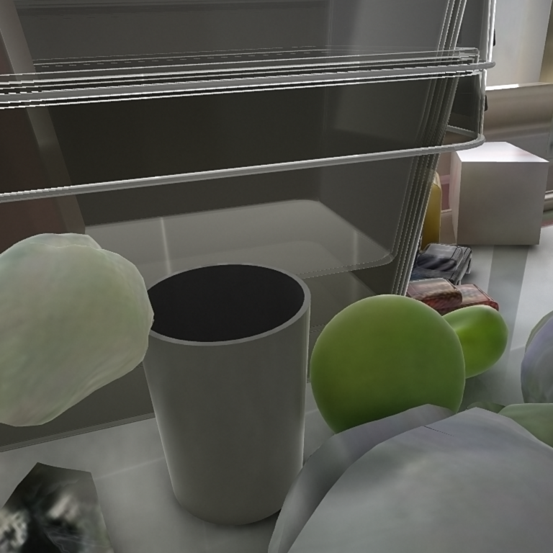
Please report the distance between the lens and the surface at (433, 397). Answer in a sentence.

It's roughly 18 centimeters from the lens.

please estimate depth for the grey cylindrical container at (252, 342)
Answer in a sentence.

Its depth is about 15 centimeters.

Looking at this photo, what's the depth of the white carton at (481, 214)? Tell me briefly.

Approximately 39 centimeters.

